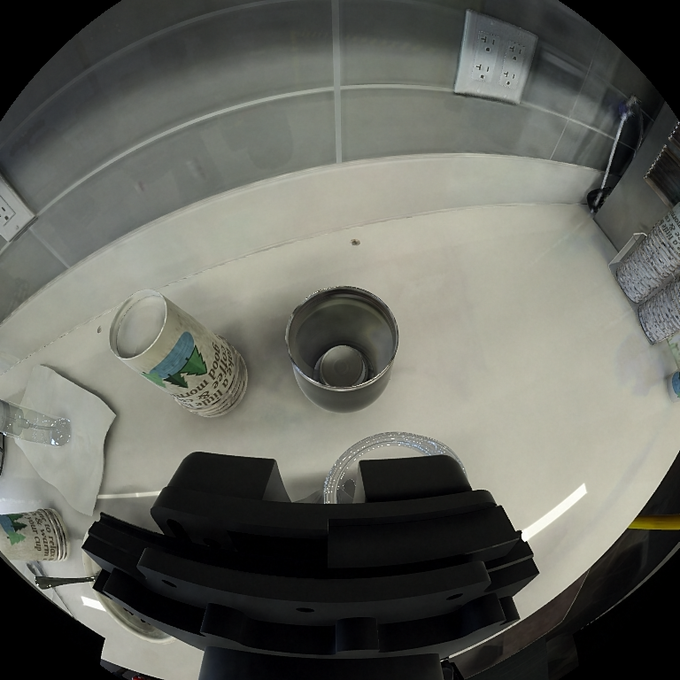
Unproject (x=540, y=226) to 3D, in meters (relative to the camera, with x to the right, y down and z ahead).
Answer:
(0.380, -0.215, 0.401)

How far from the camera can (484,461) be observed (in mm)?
254

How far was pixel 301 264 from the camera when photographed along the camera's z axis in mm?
362

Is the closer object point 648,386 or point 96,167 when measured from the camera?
point 96,167

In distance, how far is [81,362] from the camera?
12.21 inches

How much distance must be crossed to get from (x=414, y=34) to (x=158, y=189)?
1.071 ft

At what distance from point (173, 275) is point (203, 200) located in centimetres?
13.7

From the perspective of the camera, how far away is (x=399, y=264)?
0.358m

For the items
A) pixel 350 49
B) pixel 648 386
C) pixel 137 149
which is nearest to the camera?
pixel 350 49

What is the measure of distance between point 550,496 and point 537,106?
534mm

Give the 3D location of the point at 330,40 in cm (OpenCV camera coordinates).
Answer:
(-0.9, -27.9, 15.0)

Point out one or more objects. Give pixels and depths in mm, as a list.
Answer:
- white paper [62, 395]: 277 mm

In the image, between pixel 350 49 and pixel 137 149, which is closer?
pixel 350 49

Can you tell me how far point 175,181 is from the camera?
9.45 inches

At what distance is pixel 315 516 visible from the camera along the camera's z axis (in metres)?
0.035

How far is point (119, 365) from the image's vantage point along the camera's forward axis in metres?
0.308

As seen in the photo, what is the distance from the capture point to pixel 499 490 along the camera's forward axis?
239 millimetres

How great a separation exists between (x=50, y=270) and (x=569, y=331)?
2.506ft
